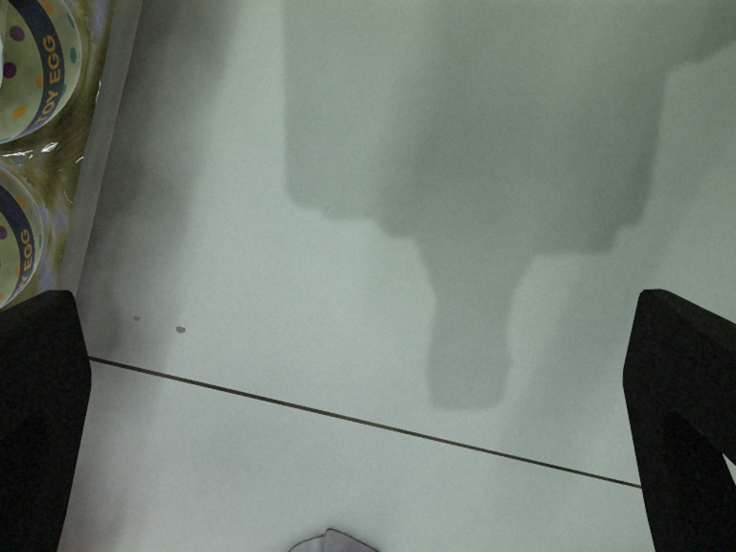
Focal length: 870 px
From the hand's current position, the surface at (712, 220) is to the right.
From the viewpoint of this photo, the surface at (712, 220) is 0.32m away.
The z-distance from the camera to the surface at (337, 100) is 0.29m.
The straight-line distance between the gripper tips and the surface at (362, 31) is 0.19m.
